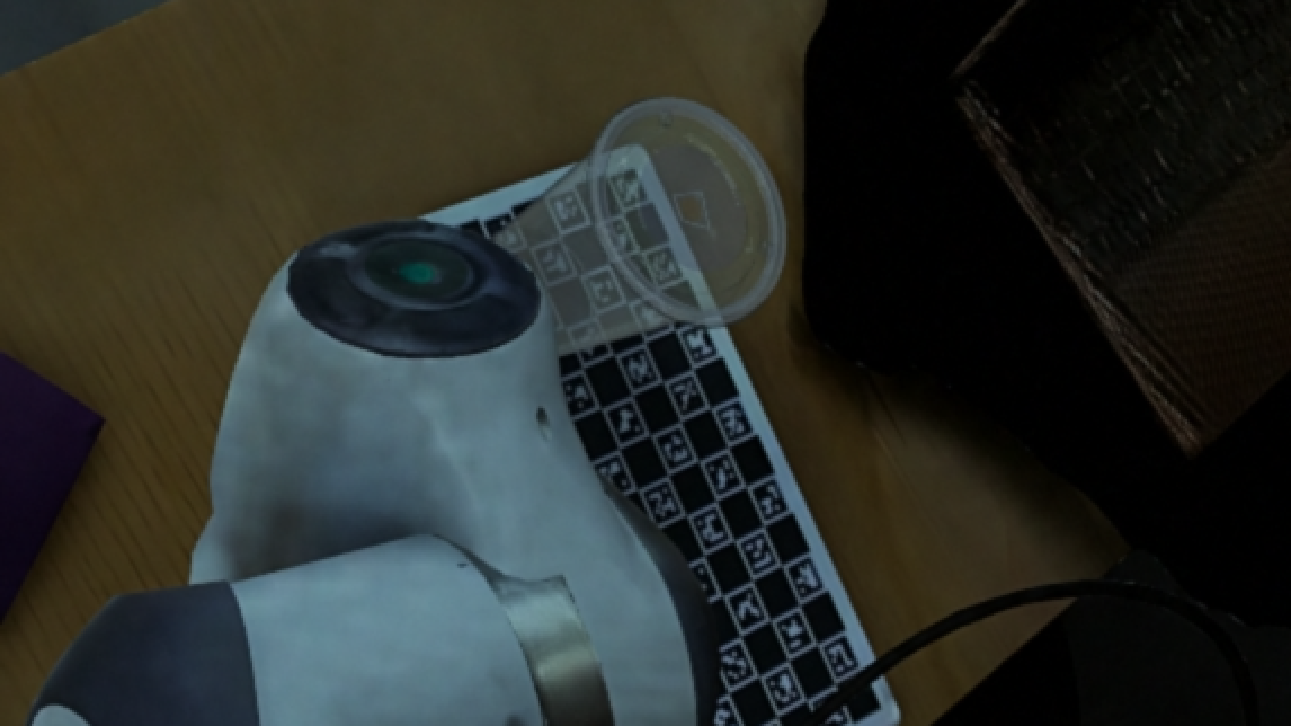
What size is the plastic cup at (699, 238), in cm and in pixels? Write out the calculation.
Physical size ≈ 10.1 cm
Opposite edges: (632, 103), (741, 321)
Apparent size = √((741 - 632)² + (321 - 103)²) = 244 px
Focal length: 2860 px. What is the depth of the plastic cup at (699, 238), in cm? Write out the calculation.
Distance from the camera = focal length · physical size / apparent size = 2860 · 10.1 / 244 = 118.4 cm
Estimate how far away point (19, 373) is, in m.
1.117
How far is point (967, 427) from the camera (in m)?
1.427
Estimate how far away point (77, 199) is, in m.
1.170
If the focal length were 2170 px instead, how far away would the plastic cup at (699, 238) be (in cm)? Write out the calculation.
Distance from the camera = focal length · physical size / apparent size = 2170 · 10.1 / 244 = 89.8 cm
